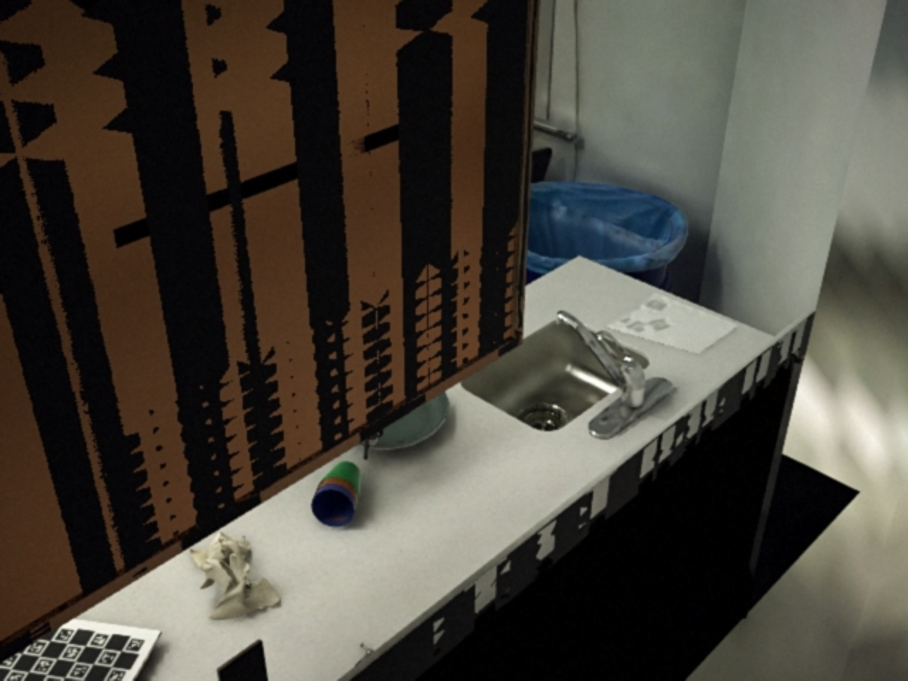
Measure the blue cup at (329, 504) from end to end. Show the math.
Actual span ≈ 7.7 cm
Edges: (312, 500), (354, 510)
Span in pixels = √((354 − 312)² + (510 − 500)²) = 43 px
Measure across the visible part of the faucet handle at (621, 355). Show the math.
Actual span ≈ 12.9 cm
Edges: (610, 333), (639, 390)
Span in pixels = √((639 − 610)² + (390 − 333)²) = 64 px
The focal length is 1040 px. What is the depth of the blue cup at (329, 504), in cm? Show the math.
Distance from the camera = focal length × actual span / span in pixels = 1040 × 7.7 / 43 = 186.2 cm
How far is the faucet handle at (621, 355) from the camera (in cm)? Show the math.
Distance from the camera = focal length × actual span / span in pixels = 1040 × 12.9 / 64 = 209.6 cm
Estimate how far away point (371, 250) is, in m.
1.137
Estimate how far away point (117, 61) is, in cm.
82.0
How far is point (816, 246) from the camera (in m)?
2.247
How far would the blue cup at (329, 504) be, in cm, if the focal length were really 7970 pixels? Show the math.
Distance from the camera = focal length × actual span / span in pixels = 7970 × 7.7 / 43 = 1427.2 cm
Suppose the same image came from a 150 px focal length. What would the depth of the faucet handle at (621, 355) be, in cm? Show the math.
Distance from the camera = focal length × actual span / span in pixels = 150 × 12.9 / 64 = 30.2 cm
